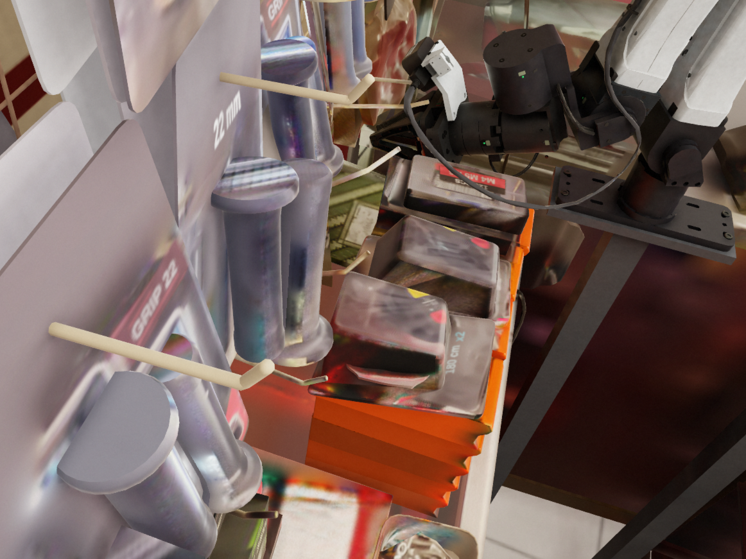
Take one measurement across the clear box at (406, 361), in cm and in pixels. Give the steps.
Physical size ≈ 10.0 cm
Edge pixels: (393, 407), (427, 293)
Size in pixels = √((427 - 393)² + (407 - 293)²) = 119 px
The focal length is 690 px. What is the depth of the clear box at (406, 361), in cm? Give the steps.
Depth = focal length × physical size / size in pixels = 690 × 10.0 / 119 = 58.0 cm
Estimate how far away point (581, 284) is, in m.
0.922
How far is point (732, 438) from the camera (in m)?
1.031
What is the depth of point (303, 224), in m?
0.392
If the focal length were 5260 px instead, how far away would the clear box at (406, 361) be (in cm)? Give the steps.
Depth = focal length × physical size / size in pixels = 5260 × 10.0 / 119 = 442.0 cm
